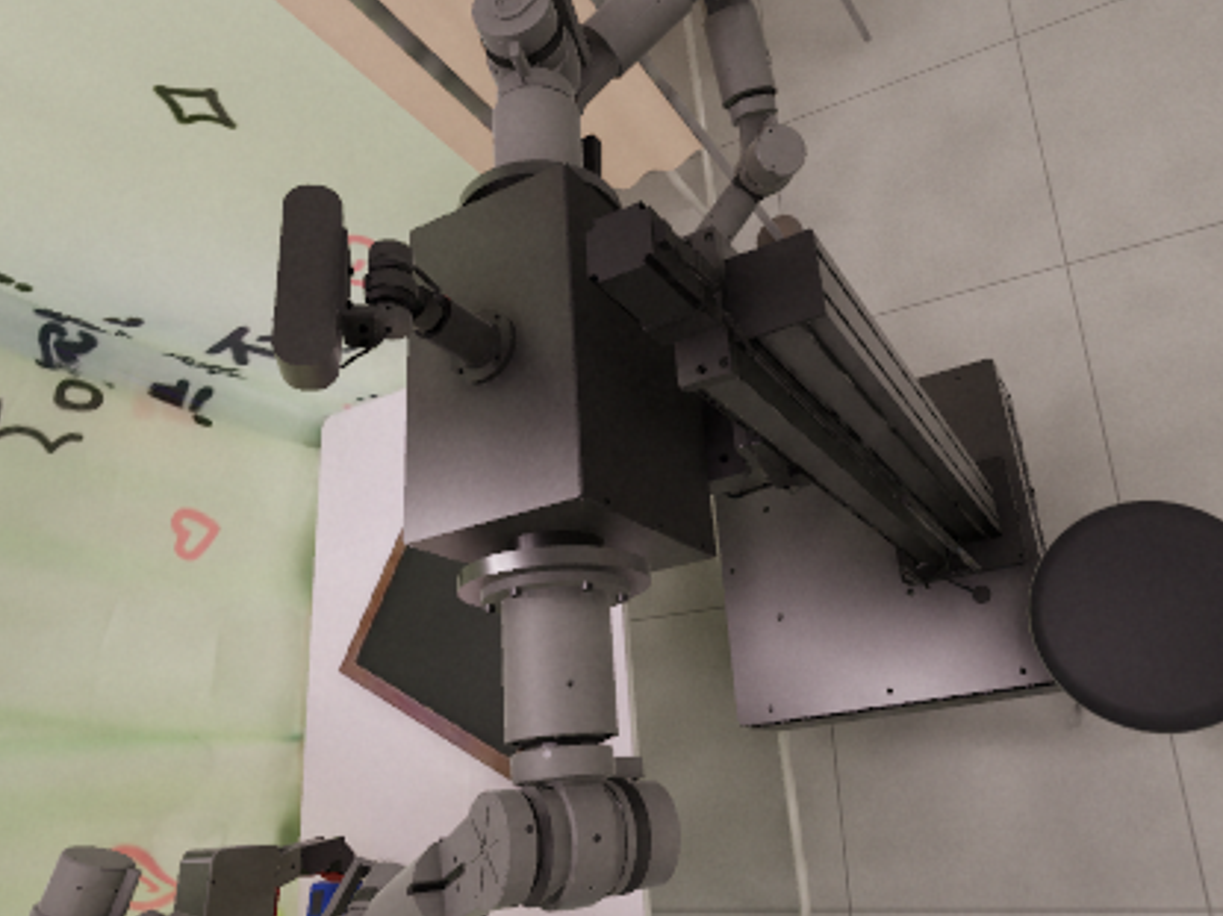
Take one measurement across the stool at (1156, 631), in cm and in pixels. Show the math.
Physical size: about 31.1 cm
Opposite edges: (1146, 733), (1170, 500)
Size in pixels = sqrt((1170 - 1146)^2 + (733 - 500)^2) = 234 px
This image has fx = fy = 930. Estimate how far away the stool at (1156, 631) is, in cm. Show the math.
Distance from the camera = focal length * physical size / size in pixels = 930 * 31.1 / 234 = 123.6 cm
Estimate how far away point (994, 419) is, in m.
1.48
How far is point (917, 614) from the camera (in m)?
1.44
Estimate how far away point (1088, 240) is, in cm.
191.1
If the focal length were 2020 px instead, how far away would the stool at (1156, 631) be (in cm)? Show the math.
Distance from the camera = focal length * physical size / size in pixels = 2020 * 31.1 / 234 = 268.5 cm
